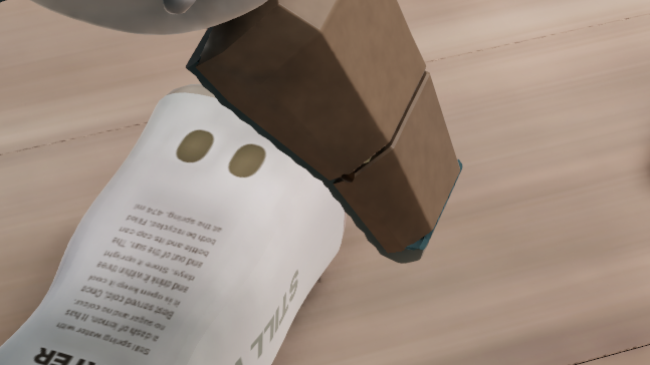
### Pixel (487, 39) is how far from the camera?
828 mm

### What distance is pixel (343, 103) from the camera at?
561 mm

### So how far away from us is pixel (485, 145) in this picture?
785 mm

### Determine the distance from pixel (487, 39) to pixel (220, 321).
219 mm

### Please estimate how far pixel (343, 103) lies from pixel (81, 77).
257 mm

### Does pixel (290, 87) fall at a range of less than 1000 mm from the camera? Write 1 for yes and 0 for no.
1

